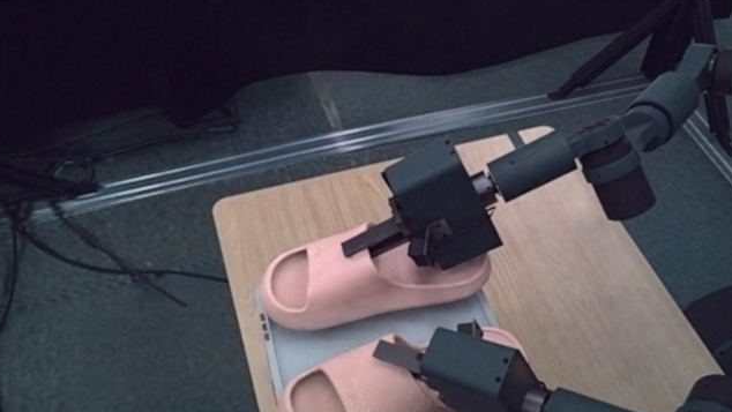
**How far is point (x=604, y=229) from where the picture was taken? Reply in plain English.**
The camera's distance to point (x=604, y=229) comes out to 1.18 m.

**For point (x=501, y=211) and point (x=286, y=8), which is farther from the camera? Reply in plain English.**
Out of point (x=501, y=211) and point (x=286, y=8), the one further from the camera is point (x=286, y=8).

**What depth would a depth sensor at the camera report for point (x=442, y=42)? Reply in plain English.**
In this image, the depth of point (x=442, y=42) is roughly 2.23 m.

**What's farther from the viewpoint: point (x=283, y=114) or point (x=710, y=390)? Reply in plain English.**
Comparing how far point (x=283, y=114) and point (x=710, y=390) are from the camera, the farther is point (x=283, y=114).

**Measure how far point (x=442, y=42) and point (x=283, y=114) are from each other. Reply in plain English.**
The real-world distance between point (x=442, y=42) and point (x=283, y=114) is approximately 0.52 m.

**Compute the depth of point (x=334, y=85) in camera coordinates. Reply in plain English.**
The z-distance from the camera to point (x=334, y=85) is 2.34 m.

**How far does point (x=286, y=8) sit from point (x=604, y=229)? Reply in plain English.**
The distance of point (x=604, y=229) from point (x=286, y=8) is about 1.32 m.

**Could you tell me how far apart point (x=710, y=390) and point (x=334, y=85) really are? Reply in plain English.**
Point (x=710, y=390) and point (x=334, y=85) are 1.84 m apart.

